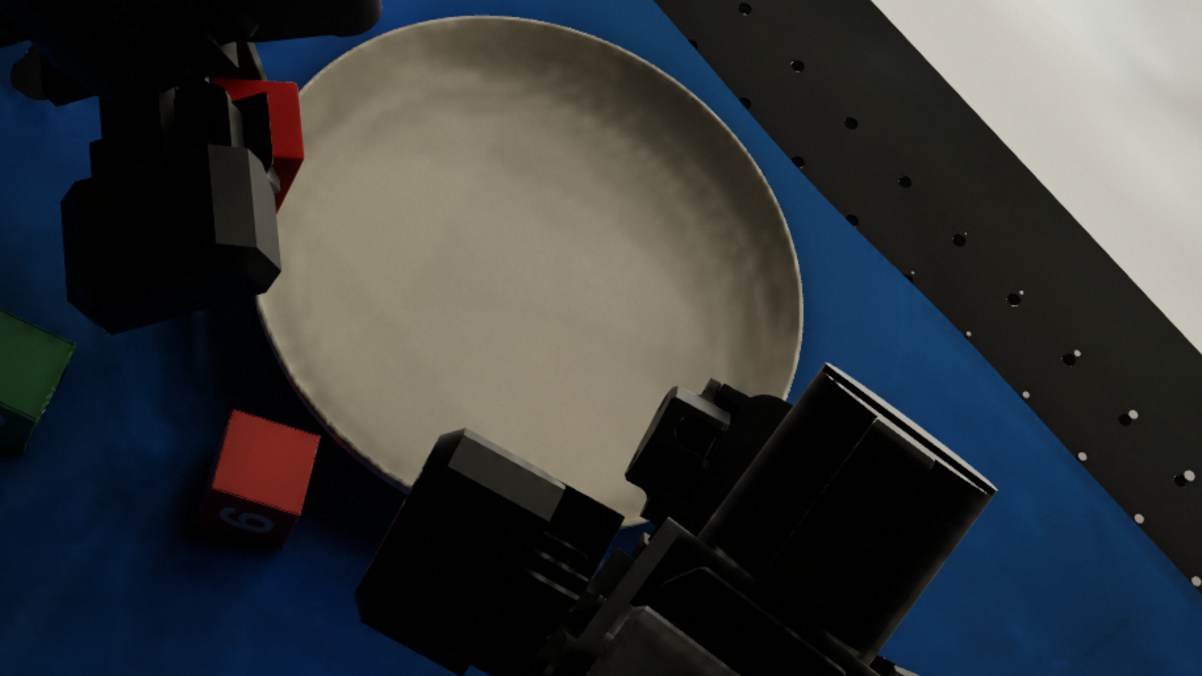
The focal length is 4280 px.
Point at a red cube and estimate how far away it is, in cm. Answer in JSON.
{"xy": [268, 500], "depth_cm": 137.9}
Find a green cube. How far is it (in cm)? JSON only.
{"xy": [7, 372], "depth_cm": 137.6}
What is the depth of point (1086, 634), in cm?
147.6
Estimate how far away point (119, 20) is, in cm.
125.8
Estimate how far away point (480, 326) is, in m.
1.465
